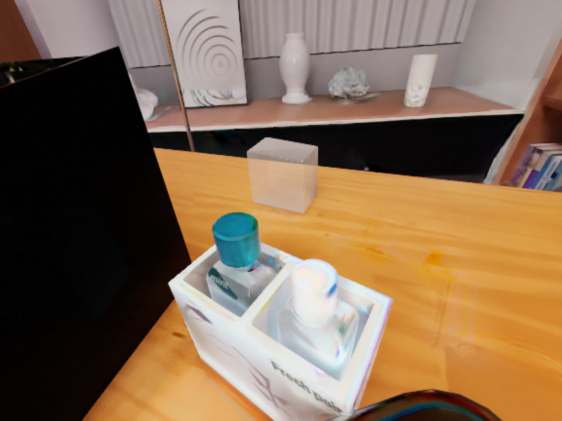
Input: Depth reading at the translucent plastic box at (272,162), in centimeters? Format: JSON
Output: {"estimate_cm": 36.4}
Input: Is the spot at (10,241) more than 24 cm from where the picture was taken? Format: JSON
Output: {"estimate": false}
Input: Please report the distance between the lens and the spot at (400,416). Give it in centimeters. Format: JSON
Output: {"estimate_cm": 11.1}
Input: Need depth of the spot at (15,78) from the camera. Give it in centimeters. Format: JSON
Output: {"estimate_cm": 19.1}
